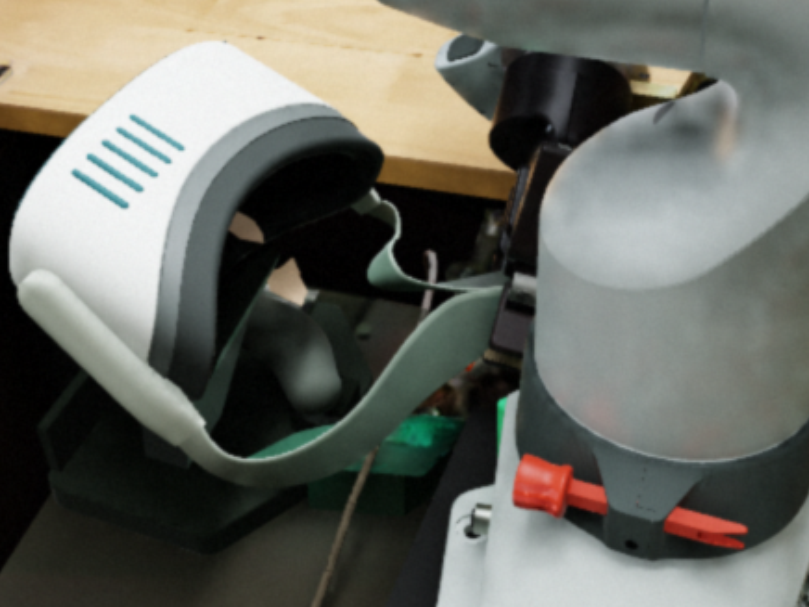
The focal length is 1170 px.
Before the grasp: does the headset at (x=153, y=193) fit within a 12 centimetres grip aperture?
No
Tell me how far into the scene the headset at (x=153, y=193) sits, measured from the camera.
About 54.6 centimetres
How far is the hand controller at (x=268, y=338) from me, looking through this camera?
About 69.8 centimetres
